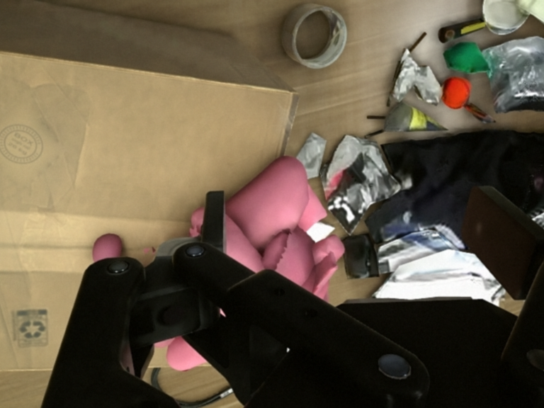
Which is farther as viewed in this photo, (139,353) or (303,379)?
(139,353)

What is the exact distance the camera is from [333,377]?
0.08 meters

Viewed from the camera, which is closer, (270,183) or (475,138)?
(270,183)

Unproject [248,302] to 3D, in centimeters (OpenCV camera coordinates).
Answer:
(-0.5, 2.0, 9.3)

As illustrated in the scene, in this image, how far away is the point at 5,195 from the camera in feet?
1.30

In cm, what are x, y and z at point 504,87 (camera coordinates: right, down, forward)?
(37.1, -18.6, 74.6)

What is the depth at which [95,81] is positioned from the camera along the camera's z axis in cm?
37.8

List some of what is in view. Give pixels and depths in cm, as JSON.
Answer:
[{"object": "white lid", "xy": [507, 16], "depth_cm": 73.6}, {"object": "black cloth", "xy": [503, 156], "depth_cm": 83.3}, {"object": "black pouch", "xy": [360, 258], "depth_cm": 85.9}, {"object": "crumpled plastic wrap", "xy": [527, 83], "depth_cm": 73.3}, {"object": "foil wrapper", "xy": [358, 166], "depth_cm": 78.5}, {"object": "green toy", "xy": [460, 57], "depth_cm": 71.5}]

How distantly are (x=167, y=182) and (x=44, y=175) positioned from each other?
10.8 cm

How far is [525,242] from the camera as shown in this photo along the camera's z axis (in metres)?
0.13

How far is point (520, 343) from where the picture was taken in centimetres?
8.2

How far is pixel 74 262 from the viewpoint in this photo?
0.44 metres

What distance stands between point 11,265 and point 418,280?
28.29 inches

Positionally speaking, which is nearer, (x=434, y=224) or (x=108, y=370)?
(x=108, y=370)

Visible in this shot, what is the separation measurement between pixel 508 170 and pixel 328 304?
0.85 m

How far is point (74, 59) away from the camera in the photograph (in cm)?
37.6

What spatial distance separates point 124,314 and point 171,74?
341 millimetres

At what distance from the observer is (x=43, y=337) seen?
1.563 feet
